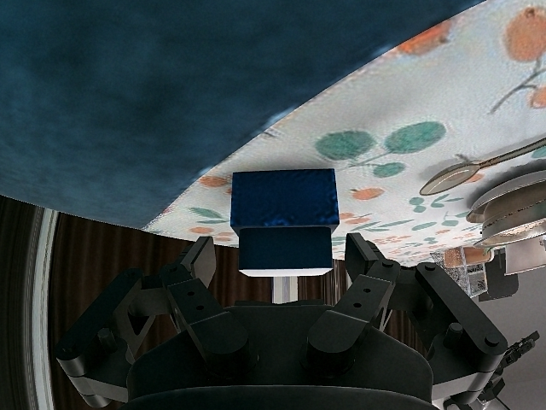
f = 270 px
> From the camera's point of view, how much farther is the white mesh rack near [466, 270] than the blue box near [285, 232] in millimeters? Return JSON.
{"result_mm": 316}
> Depth reading at the spot at pixel [131, 313] in millimeters? Return JSON.
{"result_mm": 103}
> hey which is further back, the spot at pixel [176, 236] or the grey spoon near [449, 177]
Return JSON.
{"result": "spot at pixel [176, 236]"}
> For this image, determine the depth of the steel plate near [519, 181]. Report lengths in millimeters. Return JSON.
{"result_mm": 153}
> In this photo, does the spot at pixel [111, 351] lie less than 50 mm from the point the shot was taken from? Return JSON.
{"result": false}
> What's the camera's distance to the spot at pixel [327, 307] in millimeters? Return JSON.
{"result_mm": 84}
> Answer this for the image: the spot at pixel [483, 207] closer to the camera than the spot at pixel [260, 252]? Return JSON.
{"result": false}
> What's the z-distance of the spot at pixel [287, 140] from the camera in millimeters? Return JSON.
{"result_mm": 132}
